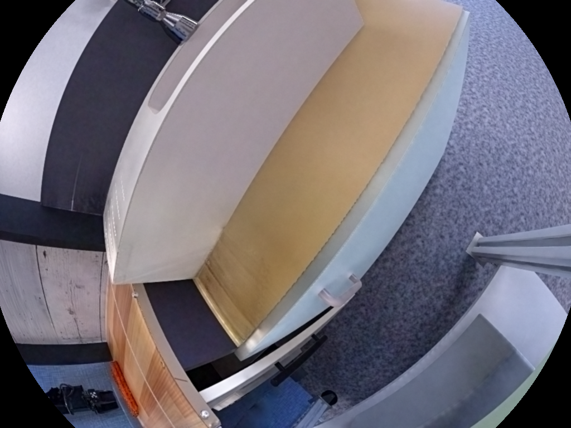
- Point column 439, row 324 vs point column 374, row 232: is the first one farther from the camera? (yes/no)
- Yes
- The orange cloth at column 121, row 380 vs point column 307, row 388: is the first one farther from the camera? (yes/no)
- No
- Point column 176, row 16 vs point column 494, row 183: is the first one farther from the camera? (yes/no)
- No
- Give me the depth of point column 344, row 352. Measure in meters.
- 0.519 meters
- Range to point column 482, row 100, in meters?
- 0.369 meters
